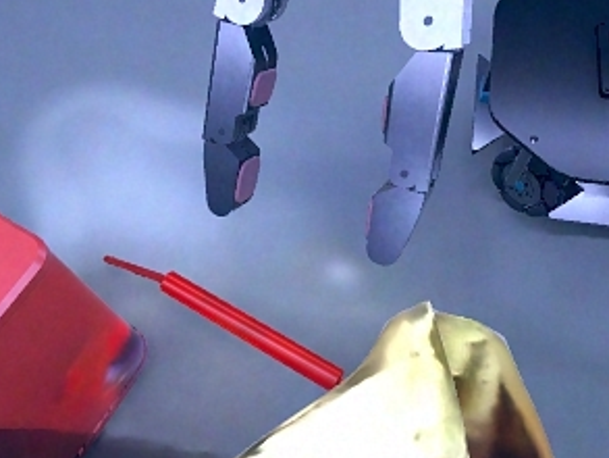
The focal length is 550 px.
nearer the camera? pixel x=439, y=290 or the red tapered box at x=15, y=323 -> the red tapered box at x=15, y=323
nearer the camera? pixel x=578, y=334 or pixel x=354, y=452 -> pixel x=354, y=452
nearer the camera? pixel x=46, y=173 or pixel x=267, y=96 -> pixel x=267, y=96
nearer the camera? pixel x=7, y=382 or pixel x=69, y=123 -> pixel x=7, y=382
